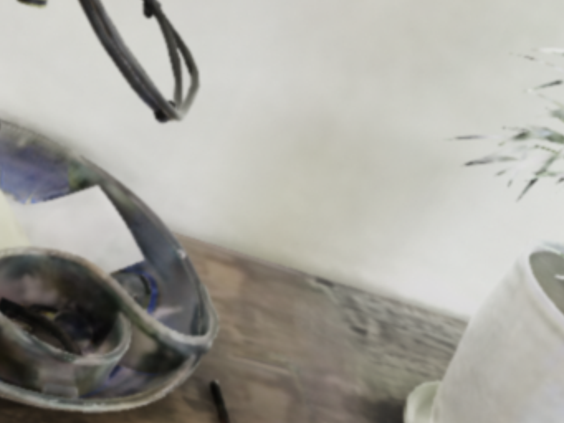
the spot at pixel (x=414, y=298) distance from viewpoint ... 42.3 in
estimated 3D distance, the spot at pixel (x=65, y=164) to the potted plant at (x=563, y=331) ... 14.6 in
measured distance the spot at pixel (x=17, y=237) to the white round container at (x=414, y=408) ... 13.0 in
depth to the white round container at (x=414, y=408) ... 34.9 in
